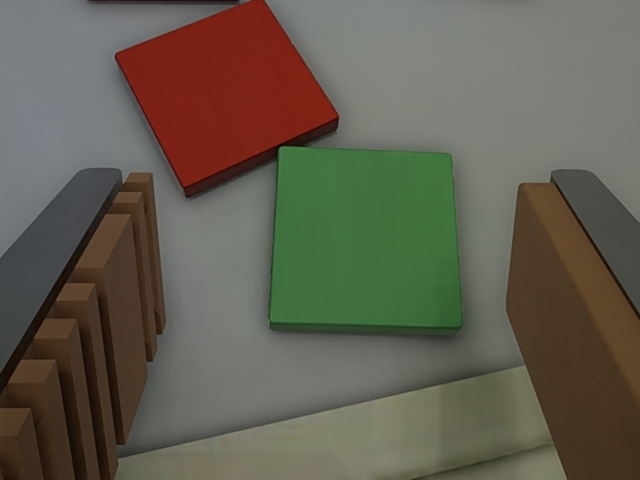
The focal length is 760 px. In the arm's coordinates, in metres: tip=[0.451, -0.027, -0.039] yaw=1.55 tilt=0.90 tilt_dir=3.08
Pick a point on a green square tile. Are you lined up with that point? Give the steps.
Green square tile: at (341, 239)
Spot straight below the gripper: (322, 334)
Gap right in the image ≈ 0.003 m
Gap up in the image ≈ 0.012 m
Image right, in the arm's axes = (cos(yaw), sin(yaw)) = (cos(1.55), sin(1.55)) = (0.021, 1.000)
Image up, in the arm's axes = (-sin(yaw), cos(yaw)) = (-1.000, 0.021)
Move = gap right * image right + gap up * image up = 0.003 * (0.021, 1.000) + 0.012 * (-1.000, 0.021) = (-0.012, 0.003) m
New position = tip + move = (0.451, -0.027) + (-0.012, 0.003) = (0.439, -0.024) m
Length of the move = sqrt((-0.012)^2 + 0.003^2) = 0.012 m
Lined up (within 0.02 m)? 0.012 < 0.02, so yes
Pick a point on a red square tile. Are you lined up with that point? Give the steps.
Red square tile: at (229, 66)
Spot straight below the gripper: (322, 334)
Gap right in the image ≈ -0.015 m
Gap up in the image ≈ 0.039 m
Image right, in the arm's axes = (cos(yaw), sin(yaw)) = (cos(1.55), sin(1.55)) = (0.021, 1.000)
Image up, in the arm's axes = (-sin(yaw), cos(yaw)) = (-1.000, 0.021)
Move = gap right * image right + gap up * image up = -0.015 * (0.021, 1.000) + 0.039 * (-1.000, 0.021) = (-0.039, -0.014) m
New position = tip + move = (0.451, -0.027) + (-0.039, -0.014) = (0.412, -0.041) m
Length of the move = sqrt((-0.039)^2 + (-0.014)^2) = 0.041 m
Lined up (within 0.02 m)? 0.041 >= 0.02, so no
